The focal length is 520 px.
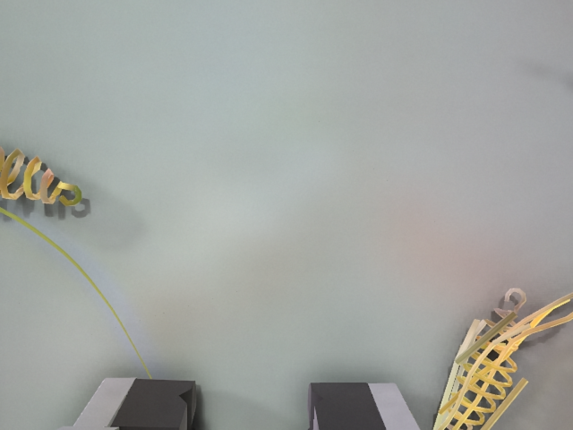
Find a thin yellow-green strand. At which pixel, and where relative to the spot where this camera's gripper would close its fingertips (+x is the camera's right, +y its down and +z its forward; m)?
(29, 226), offset (-0.035, -0.033, -0.009)

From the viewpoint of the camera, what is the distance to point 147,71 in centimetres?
8.2

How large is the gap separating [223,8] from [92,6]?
0.02m

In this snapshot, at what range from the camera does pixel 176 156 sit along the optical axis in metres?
0.08

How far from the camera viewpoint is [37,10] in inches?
3.14

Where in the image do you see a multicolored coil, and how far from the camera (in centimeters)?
(5, 167), 7.7 centimeters

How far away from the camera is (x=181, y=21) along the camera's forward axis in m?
0.08

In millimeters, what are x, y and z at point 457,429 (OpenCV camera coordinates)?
(28, 35, 85)

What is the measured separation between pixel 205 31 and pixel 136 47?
0.01 meters

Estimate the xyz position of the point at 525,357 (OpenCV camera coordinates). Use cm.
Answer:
(4.2, 2.5, 9.1)

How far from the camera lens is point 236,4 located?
0.08 metres

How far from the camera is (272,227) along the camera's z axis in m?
0.09

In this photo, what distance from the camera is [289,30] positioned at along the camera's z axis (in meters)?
0.08

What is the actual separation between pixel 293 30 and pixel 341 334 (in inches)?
1.99

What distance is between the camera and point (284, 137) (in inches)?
3.30

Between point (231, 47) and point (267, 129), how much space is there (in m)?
0.01
